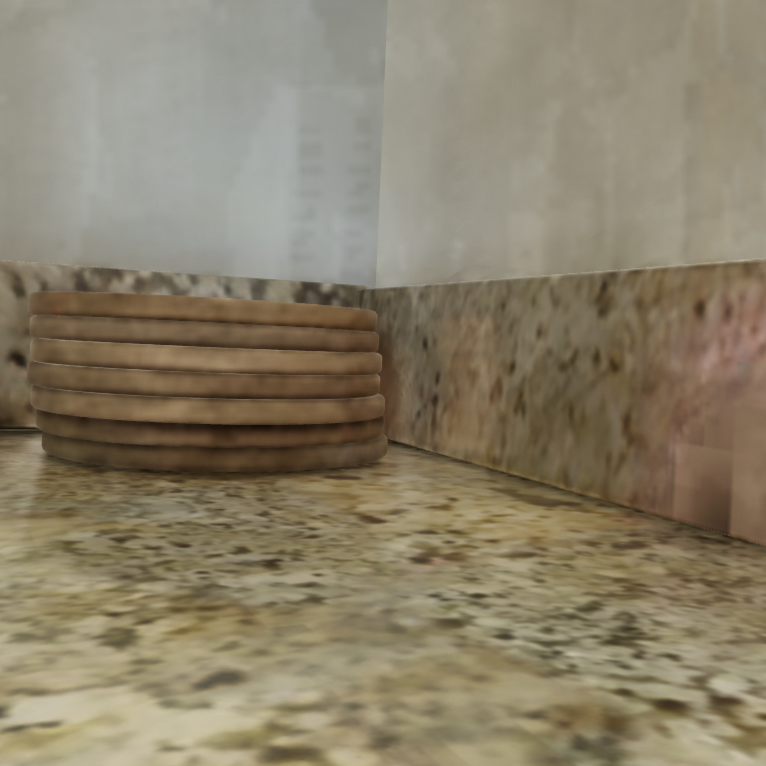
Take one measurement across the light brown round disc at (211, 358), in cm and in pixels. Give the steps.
True size ≈ 17.0 cm
Opposite edges: (30, 351), (381, 366)
Size in pixels = √((381 - 30)² + (366 - 351)²) = 351 px
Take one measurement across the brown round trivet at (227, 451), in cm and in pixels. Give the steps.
True size ≈ 16.8 cm
Opposite edges: (45, 451), (386, 452)
Size in pixels = √((386 - 45)² + (452 - 451)²) = 341 px
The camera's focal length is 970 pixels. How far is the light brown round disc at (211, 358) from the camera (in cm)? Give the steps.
Depth = focal length × true size / size in pixels = 970 × 17.0 / 351 = 47.0 cm
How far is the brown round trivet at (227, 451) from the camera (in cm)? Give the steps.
Depth = focal length × true size / size in pixels = 970 × 16.8 / 341 = 47.8 cm
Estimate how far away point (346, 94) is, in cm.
68.7
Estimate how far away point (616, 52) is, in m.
0.450
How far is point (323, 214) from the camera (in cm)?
68.4
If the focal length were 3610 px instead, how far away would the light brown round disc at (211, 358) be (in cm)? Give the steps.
Depth = focal length × true size / size in pixels = 3610 × 17.0 / 351 = 174.8 cm
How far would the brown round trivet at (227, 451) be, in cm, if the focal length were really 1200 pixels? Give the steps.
Depth = focal length × true size / size in pixels = 1200 × 16.8 / 341 = 59.1 cm
